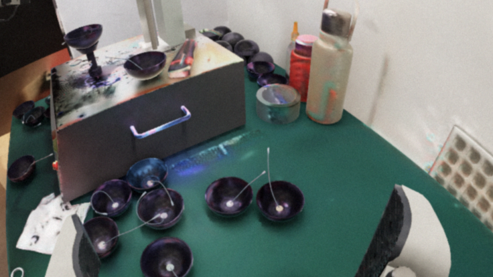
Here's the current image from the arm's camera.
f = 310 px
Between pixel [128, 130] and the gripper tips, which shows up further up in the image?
Pixel [128, 130].
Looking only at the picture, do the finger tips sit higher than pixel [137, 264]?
Yes.
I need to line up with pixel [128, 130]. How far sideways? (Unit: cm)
18.1 cm to the left.
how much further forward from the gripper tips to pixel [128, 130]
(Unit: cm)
35.0 cm.
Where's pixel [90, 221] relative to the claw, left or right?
Left.
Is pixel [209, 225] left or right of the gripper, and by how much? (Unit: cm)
3.8 cm to the left.
